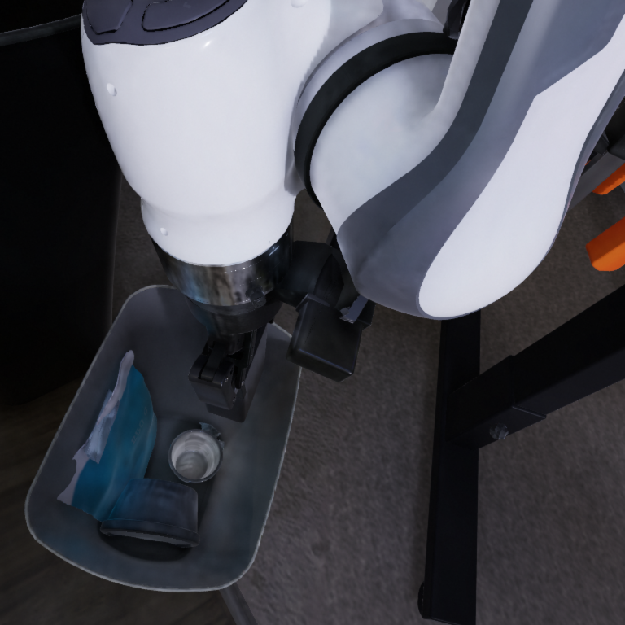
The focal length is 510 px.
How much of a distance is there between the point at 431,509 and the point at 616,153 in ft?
2.08

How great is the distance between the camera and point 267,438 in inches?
22.14

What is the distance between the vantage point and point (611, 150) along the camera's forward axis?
0.832 feet

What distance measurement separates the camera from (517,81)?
145 millimetres

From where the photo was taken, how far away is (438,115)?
17.1cm

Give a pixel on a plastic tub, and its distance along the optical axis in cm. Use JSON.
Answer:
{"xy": [175, 518], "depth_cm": 62.0}

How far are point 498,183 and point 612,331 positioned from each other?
1.491 ft

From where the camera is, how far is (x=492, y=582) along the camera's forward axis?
80.4 cm

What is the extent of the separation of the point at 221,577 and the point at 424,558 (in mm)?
445

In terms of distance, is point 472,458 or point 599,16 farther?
point 472,458

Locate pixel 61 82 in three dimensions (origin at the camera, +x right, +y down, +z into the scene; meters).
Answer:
(-0.162, -0.148, 0.326)

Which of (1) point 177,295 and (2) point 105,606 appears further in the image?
(2) point 105,606

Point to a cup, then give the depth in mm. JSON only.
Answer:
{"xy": [201, 461], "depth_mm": 750}

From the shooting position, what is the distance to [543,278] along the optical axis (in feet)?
3.92

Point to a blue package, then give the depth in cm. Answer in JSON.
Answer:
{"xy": [108, 475], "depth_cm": 57.7}

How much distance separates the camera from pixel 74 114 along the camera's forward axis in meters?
0.36

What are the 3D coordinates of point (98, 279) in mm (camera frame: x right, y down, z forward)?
(-244, -38, 578)

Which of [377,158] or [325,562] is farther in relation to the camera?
[325,562]

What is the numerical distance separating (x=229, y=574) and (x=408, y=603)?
1.372ft

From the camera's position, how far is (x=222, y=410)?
555 mm
